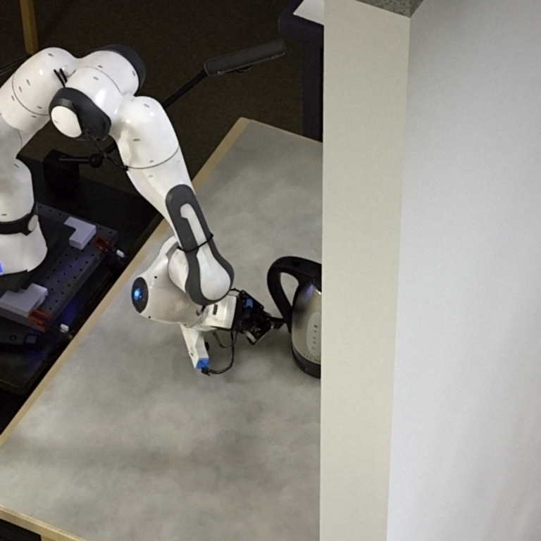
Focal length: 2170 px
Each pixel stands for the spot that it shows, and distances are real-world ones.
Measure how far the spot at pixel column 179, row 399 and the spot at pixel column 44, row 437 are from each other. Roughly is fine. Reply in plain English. Around 0.3 m, point to point.
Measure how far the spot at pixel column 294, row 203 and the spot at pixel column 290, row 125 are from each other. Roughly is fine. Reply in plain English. Around 1.3 m, point to point.
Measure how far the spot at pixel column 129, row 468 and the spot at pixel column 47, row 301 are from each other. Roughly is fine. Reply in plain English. Around 0.5 m, point to point.
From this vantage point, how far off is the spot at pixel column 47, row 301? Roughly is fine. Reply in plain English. Approximately 4.5 m.
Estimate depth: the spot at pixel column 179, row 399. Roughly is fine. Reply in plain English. 4.3 m from the camera.
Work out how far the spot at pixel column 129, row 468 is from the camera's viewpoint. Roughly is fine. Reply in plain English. Depth: 4.2 m.
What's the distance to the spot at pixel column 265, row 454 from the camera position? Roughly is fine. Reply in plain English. Its depth is about 4.2 m.
